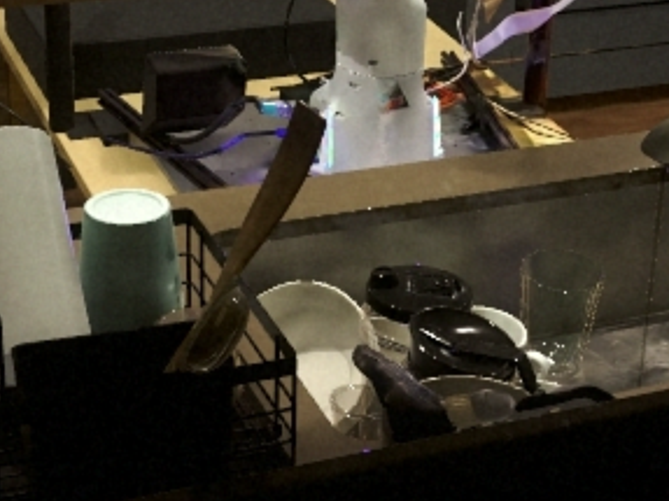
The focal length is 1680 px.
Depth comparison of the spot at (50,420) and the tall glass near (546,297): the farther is the tall glass near (546,297).
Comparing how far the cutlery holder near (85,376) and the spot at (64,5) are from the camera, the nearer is the cutlery holder near (85,376).
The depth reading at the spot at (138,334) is 1.21 metres.
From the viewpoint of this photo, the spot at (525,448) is 1.14 metres away.
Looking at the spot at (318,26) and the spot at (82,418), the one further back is the spot at (318,26).
